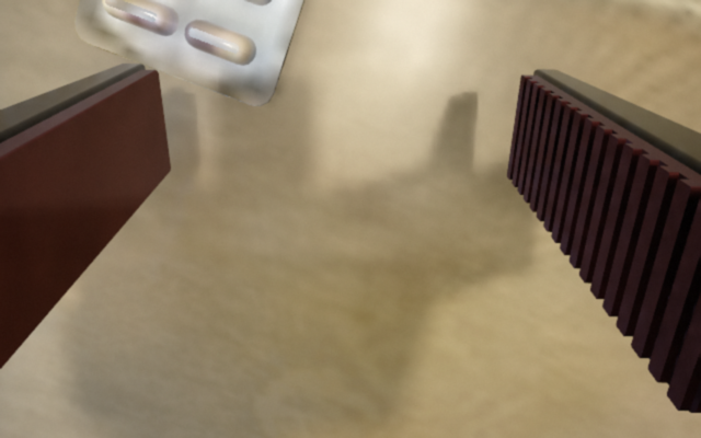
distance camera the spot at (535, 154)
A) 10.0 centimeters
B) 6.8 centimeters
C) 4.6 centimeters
A
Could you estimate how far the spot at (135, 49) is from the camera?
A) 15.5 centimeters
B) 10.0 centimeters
A
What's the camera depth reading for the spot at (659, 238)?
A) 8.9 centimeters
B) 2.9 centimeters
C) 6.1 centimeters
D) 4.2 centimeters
C
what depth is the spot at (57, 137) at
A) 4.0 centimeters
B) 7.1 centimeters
B
